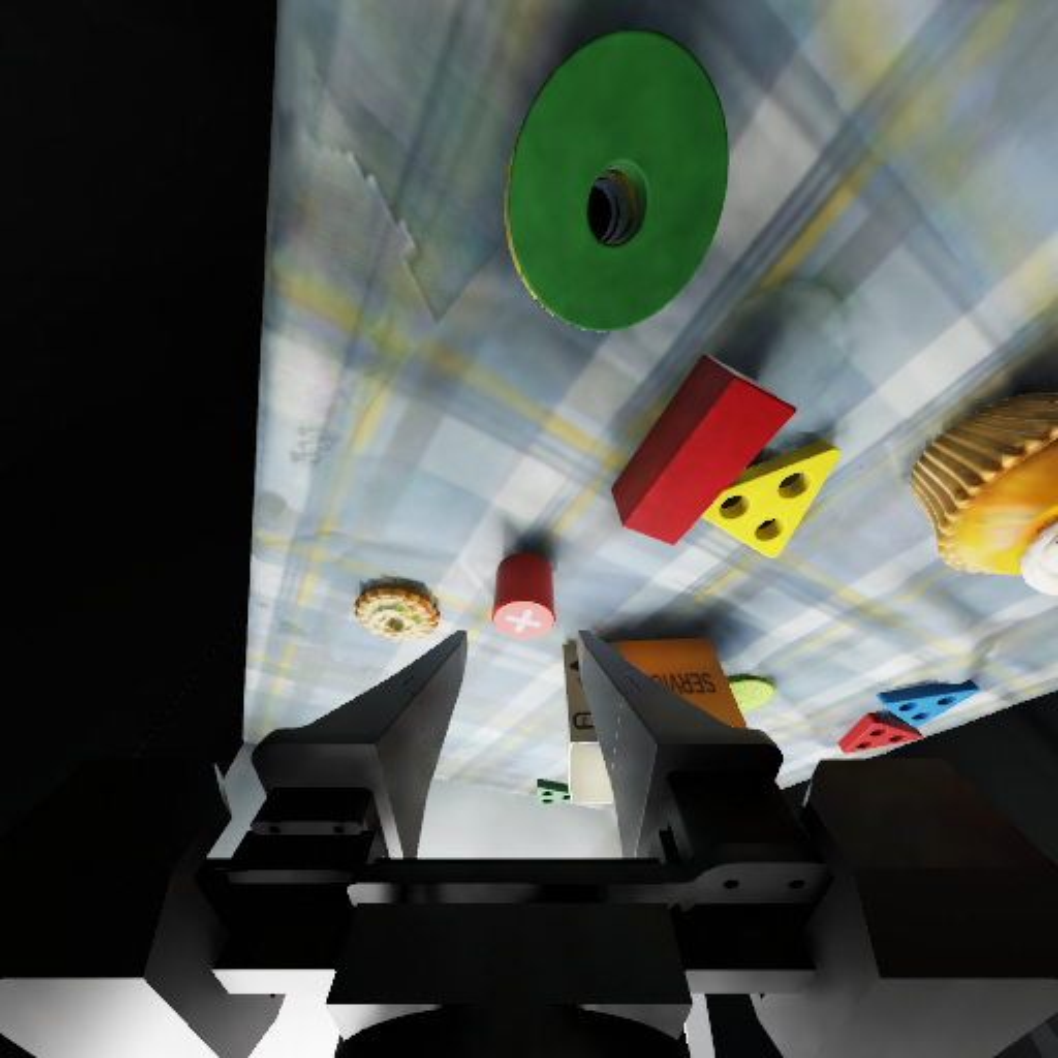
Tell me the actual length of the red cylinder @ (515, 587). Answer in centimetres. about 3.9 centimetres
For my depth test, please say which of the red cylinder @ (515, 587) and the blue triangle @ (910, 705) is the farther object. the blue triangle
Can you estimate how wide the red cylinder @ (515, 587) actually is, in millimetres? about 26 millimetres
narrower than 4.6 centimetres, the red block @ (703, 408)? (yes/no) yes
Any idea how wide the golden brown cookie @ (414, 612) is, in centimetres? about 4.5 centimetres
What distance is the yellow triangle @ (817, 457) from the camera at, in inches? about 5.4 inches
